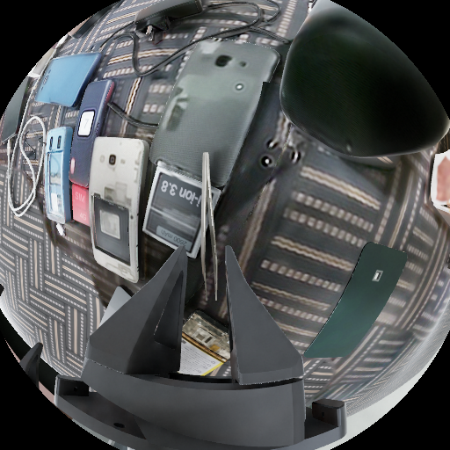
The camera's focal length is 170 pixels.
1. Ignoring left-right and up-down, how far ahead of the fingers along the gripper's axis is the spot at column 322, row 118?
1.3 cm
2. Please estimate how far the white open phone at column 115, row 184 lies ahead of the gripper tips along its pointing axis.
5.0 cm
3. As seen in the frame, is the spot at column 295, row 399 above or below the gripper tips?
below
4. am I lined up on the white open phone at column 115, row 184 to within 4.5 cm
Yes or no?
no
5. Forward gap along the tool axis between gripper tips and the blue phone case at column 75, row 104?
10.4 cm
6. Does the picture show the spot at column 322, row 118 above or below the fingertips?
above
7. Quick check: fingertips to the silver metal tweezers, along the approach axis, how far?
2.8 cm
